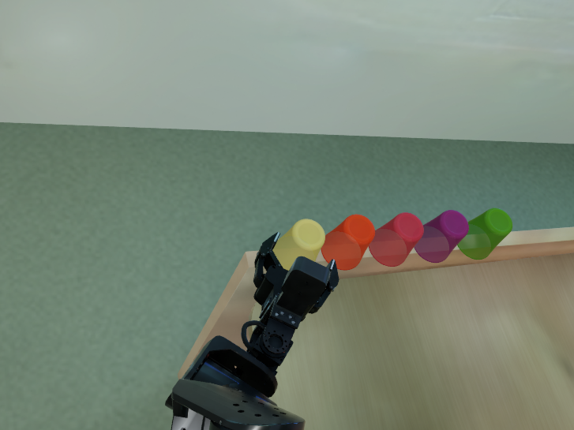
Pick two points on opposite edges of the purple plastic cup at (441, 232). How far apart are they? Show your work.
Real span ≈ 10.4 cm
Opposite edges: (421, 257), (459, 212)
Span in pixels = √((459 − 421)² + (257 − 212)²) = 59 px
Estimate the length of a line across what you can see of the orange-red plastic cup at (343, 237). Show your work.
Real span ≈ 6.9 cm
Opposite edges: (331, 231), (365, 250)
Span in pixels = √((365 − 331)² + (250 − 231)²) = 39 px
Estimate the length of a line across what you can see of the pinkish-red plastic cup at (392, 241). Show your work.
Real span ≈ 10.3 cm
Opposite edges: (378, 261), (412, 214)
Span in pixels = √((412 − 378)² + (261 − 214)²) = 58 px
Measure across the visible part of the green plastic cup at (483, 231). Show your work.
Real span ≈ 10.4 cm
Opposite edges: (463, 253), (504, 210)
Span in pixels = √((504 − 463)² + (253 − 210)²) = 59 px
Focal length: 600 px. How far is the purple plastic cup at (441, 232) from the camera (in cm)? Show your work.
Depth = focal length × real span / span in pixels = 600 × 10.4 / 59 = 105.8 cm
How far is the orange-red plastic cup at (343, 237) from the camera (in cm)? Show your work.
Depth = focal length × real span / span in pixels = 600 × 6.9 / 39 = 106.2 cm
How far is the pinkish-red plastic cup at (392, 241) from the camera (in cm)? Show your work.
Depth = focal length × real span / span in pixels = 600 × 10.3 / 58 = 106.6 cm
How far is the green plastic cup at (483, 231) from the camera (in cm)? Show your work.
Depth = focal length × real span / span in pixels = 600 × 10.4 / 59 = 105.8 cm
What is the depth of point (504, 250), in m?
1.185
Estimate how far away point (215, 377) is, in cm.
72.6
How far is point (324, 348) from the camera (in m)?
1.043
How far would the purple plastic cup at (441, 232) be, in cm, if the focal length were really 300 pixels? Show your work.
Depth = focal length × real span / span in pixels = 300 × 10.4 / 59 = 52.9 cm
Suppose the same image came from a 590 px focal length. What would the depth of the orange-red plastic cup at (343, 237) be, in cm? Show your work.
Depth = focal length × real span / span in pixels = 590 × 6.9 / 39 = 104.4 cm
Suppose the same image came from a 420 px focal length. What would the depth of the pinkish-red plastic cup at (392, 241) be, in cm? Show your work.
Depth = focal length × real span / span in pixels = 420 × 10.3 / 58 = 74.6 cm
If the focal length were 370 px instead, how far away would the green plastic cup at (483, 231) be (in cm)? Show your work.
Depth = focal length × real span / span in pixels = 370 × 10.4 / 59 = 65.2 cm
